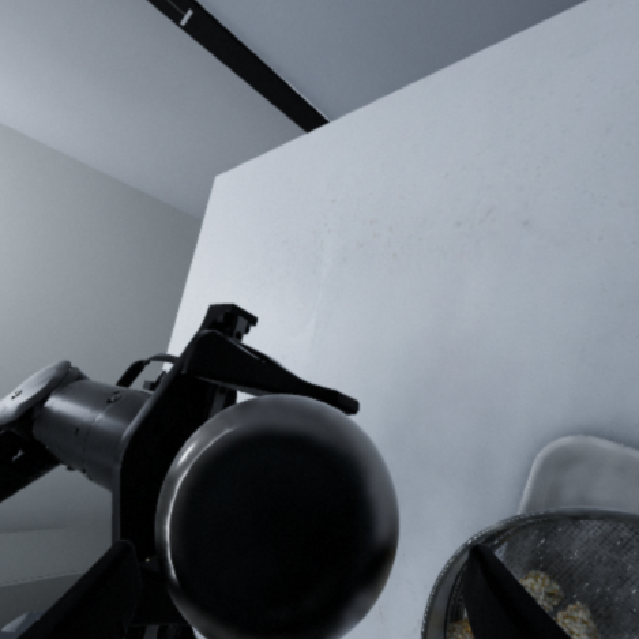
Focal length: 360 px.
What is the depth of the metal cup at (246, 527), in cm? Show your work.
Actual size ≈ 6.4 cm
Endpoints: (155, 527), (398, 527)
Size in the image = 398 - 155 = 243 px
Distance = focal length · actual size / size in the image = 360 · 6.4 / 243 = 9.5 cm
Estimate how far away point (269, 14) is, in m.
0.883
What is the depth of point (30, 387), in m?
0.252
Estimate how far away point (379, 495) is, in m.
0.096
